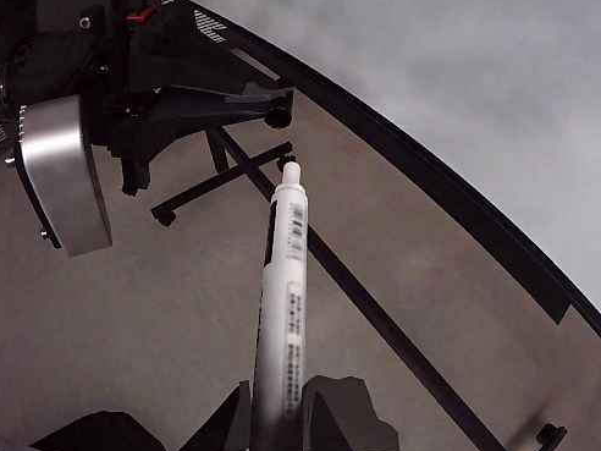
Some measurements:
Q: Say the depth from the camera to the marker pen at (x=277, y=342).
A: Roughly 10 cm from the viewpoint.
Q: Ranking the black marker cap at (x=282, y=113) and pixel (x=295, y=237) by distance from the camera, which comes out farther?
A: That's the black marker cap at (x=282, y=113).
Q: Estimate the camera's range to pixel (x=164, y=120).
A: Somewhere near 17 cm.
